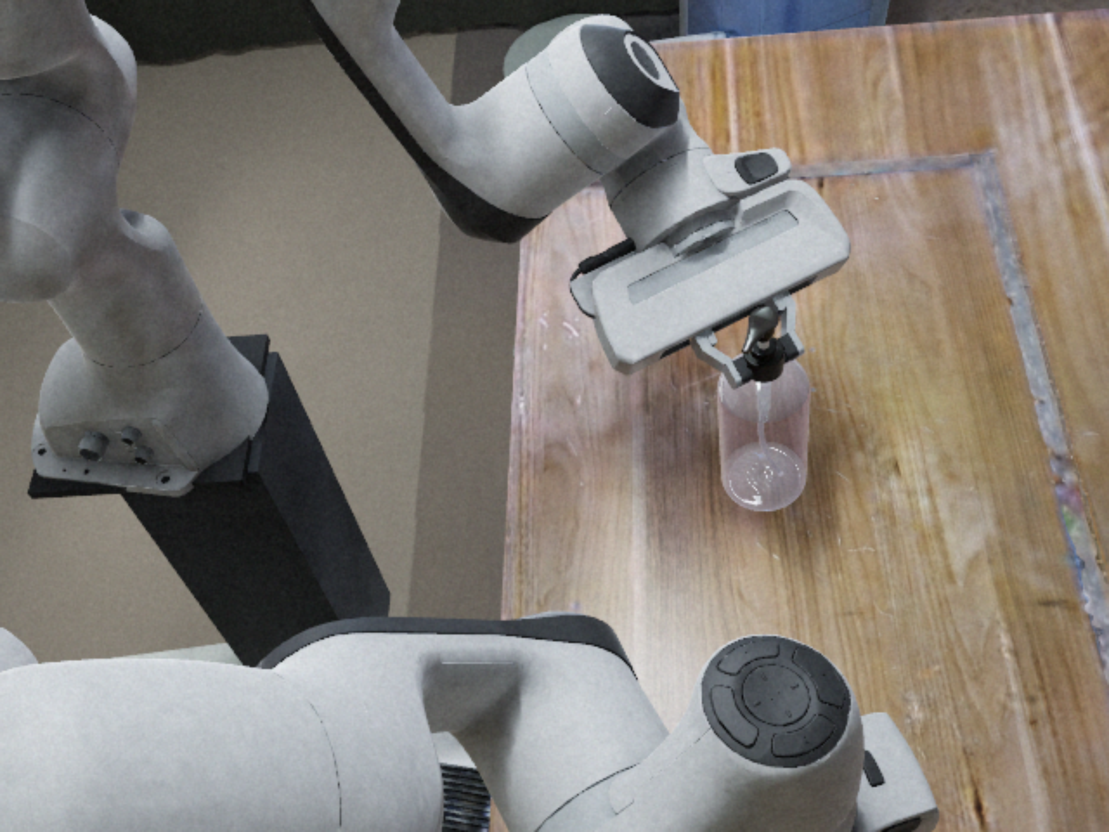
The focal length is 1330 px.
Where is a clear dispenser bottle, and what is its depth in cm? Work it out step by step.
Pixel: (780, 406)
Edge pixels: (719, 435), (809, 435)
Apparent size = 809 - 719 = 90 px
Real size: about 6.9 cm
Depth = focal length * real size / apparent size = 1330 * 6.9 / 90 = 102.0 cm
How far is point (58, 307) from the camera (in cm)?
105.3
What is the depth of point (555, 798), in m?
0.636
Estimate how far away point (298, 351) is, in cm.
242.6
